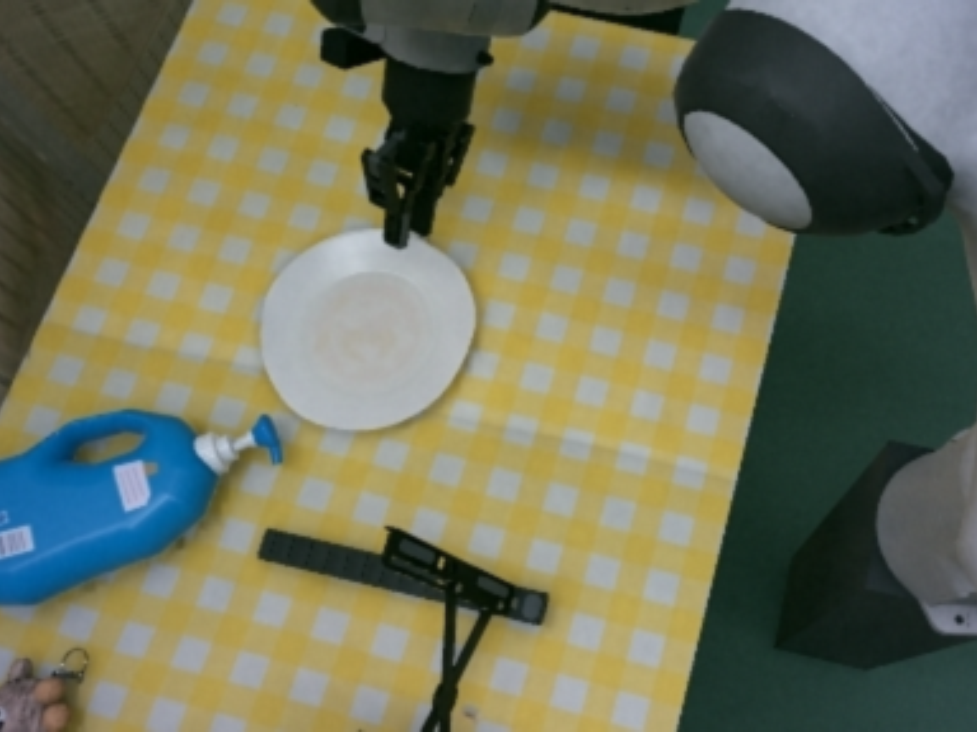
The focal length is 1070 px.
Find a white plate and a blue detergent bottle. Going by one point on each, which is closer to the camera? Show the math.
White plate: at (395, 324), depth: about 103.9 cm
Blue detergent bottle: at (59, 504), depth: about 92.9 cm
Depths: 92.9 < 103.9
Closer to the camera: blue detergent bottle
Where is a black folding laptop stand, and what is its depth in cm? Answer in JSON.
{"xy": [403, 555], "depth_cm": 76.5}
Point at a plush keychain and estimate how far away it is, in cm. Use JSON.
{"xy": [34, 695], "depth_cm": 90.0}
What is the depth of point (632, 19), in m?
1.990
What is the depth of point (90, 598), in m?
0.966
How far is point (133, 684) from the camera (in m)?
0.940
